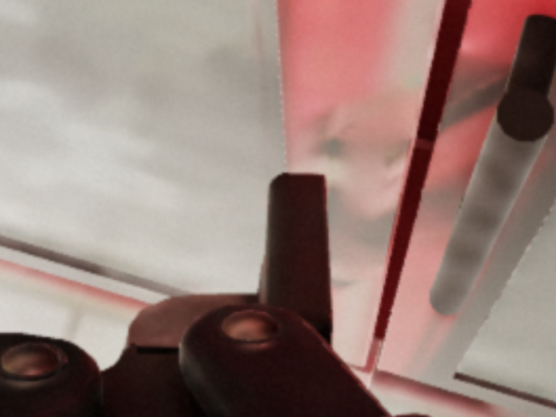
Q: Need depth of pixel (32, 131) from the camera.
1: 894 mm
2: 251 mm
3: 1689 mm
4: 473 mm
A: 4: 473 mm
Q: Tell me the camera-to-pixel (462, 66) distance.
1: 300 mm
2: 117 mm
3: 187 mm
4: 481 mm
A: 1: 300 mm
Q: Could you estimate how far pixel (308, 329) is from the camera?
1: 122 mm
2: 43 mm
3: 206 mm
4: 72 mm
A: 1: 122 mm
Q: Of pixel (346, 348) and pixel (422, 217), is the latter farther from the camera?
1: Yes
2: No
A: 2: No
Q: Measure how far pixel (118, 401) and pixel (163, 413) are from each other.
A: 4 mm.
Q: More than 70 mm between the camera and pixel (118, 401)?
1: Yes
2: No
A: 1: Yes
